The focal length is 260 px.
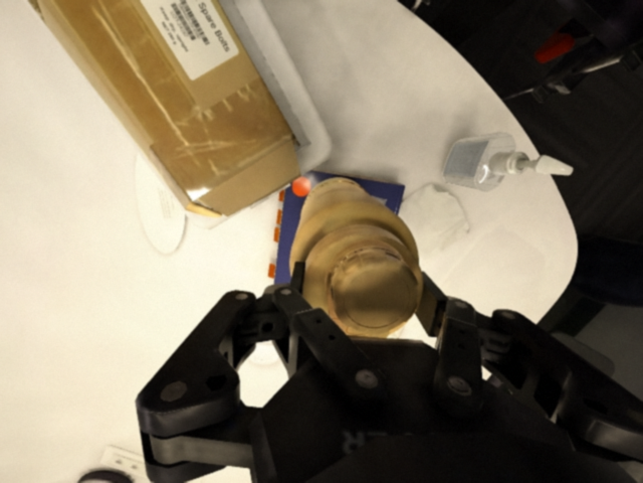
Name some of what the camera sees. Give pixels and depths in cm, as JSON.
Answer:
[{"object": "brown cardboard box", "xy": [174, 77], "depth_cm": 23.1}, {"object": "clear hand sanitizer bottle", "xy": [488, 155], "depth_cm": 33.2}]

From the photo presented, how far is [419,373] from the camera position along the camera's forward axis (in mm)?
82

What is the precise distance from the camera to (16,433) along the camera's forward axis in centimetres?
58.6

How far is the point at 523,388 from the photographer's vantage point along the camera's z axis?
0.102m

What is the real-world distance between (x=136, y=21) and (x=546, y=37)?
4.711 ft

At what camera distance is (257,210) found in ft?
1.474

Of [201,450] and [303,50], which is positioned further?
[303,50]

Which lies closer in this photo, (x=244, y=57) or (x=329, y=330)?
(x=329, y=330)

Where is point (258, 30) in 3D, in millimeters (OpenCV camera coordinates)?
(-65, -217, 270)

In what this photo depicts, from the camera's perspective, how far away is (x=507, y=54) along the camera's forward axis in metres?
1.030

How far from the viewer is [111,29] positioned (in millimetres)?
217

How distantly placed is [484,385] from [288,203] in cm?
34.9

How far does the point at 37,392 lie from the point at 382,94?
89.5cm

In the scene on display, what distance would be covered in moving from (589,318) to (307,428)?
6.133ft

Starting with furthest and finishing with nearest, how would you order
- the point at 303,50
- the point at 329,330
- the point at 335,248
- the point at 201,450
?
1. the point at 303,50
2. the point at 335,248
3. the point at 329,330
4. the point at 201,450

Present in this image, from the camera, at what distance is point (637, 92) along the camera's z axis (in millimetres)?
1086

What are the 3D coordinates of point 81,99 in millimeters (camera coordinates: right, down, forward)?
(-357, -212, 390)

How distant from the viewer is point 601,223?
1.260 metres
